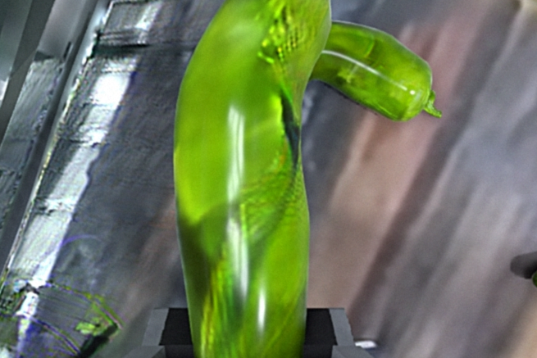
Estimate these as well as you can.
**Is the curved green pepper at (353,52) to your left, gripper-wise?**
No

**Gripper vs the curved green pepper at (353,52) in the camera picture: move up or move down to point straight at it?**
Up

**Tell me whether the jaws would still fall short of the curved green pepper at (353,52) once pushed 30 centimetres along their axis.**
No

